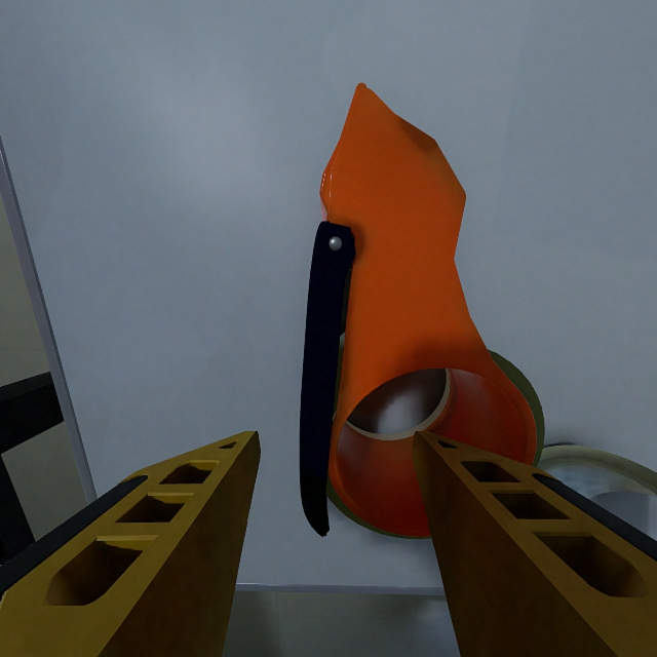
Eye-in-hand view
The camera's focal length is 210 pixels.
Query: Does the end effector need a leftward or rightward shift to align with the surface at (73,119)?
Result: left
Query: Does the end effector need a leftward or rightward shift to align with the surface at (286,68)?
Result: left
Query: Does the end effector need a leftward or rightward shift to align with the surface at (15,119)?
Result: left
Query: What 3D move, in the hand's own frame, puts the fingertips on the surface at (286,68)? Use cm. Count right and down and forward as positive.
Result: (-2.4, -15.5, 7.7)
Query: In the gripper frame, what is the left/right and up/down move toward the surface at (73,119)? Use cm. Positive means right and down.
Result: (-13.5, -13.5)
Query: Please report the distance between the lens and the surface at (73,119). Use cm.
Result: 10.9
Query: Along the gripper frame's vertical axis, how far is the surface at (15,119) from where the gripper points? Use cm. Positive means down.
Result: -13.5
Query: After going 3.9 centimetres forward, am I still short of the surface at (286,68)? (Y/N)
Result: Y
